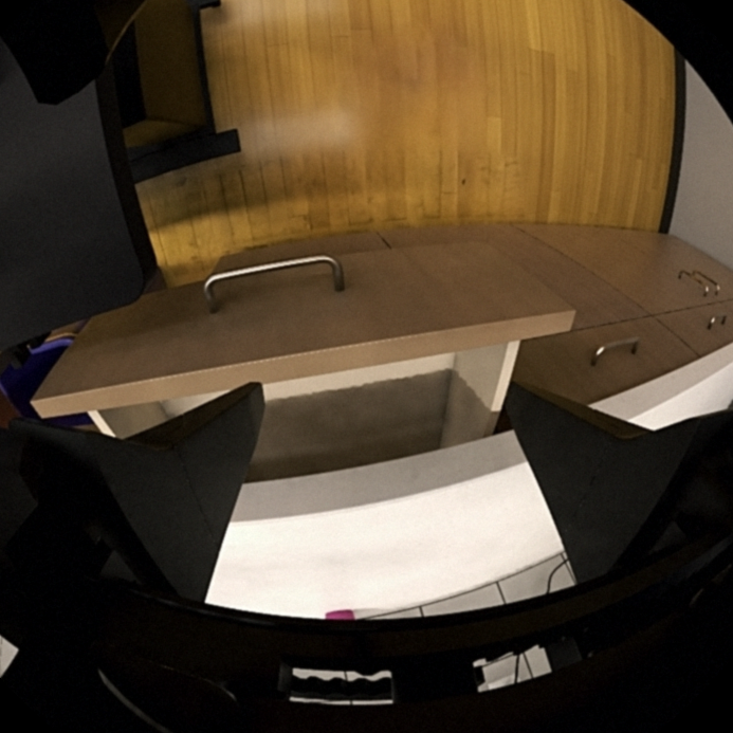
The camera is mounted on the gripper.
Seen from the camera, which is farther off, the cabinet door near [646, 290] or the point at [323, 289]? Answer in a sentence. When the cabinet door near [646, 290] and the point at [323, 289] are compared by camera distance, the farther is the cabinet door near [646, 290].
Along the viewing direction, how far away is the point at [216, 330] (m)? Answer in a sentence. The point at [216, 330] sits 0.218 metres from the camera.
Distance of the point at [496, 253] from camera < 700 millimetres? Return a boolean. true
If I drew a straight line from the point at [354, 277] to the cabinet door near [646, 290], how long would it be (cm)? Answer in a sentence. The real-world distance between the point at [354, 277] and the cabinet door near [646, 290] is approximately 73.0 centimetres.
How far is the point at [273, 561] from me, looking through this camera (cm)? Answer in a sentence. The point at [273, 561] appears at a camera distance of 28.4 centimetres.
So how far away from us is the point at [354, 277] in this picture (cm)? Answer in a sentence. The point at [354, 277] has a depth from the camera of 26.8 centimetres.
